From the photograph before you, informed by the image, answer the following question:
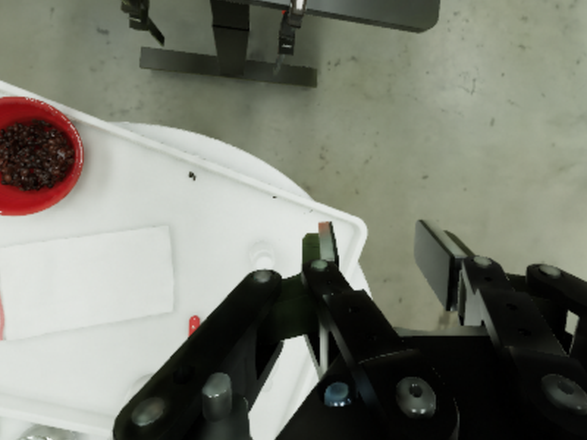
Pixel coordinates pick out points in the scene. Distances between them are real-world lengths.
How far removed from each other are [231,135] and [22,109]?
813 millimetres

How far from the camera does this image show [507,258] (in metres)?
1.572

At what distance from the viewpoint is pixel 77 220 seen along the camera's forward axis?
56.2 centimetres

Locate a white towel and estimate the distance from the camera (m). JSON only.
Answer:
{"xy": [126, 277], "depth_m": 0.592}

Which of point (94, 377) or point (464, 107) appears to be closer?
point (94, 377)

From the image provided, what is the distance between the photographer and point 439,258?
135 millimetres

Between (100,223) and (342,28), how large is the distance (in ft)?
3.667

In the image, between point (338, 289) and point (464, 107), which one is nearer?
point (338, 289)

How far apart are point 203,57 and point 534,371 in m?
1.261

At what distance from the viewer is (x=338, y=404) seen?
0.077 m

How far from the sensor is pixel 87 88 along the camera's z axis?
1150mm

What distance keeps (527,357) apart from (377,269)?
1449mm

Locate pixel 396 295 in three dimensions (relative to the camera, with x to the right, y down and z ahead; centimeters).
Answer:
(43.7, 27.7, 152.2)

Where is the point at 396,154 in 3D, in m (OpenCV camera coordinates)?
(0.430, -0.291, 1.380)

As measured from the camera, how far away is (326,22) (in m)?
1.209

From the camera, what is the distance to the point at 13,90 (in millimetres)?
481

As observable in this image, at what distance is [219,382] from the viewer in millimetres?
80

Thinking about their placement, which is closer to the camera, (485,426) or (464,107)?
(485,426)
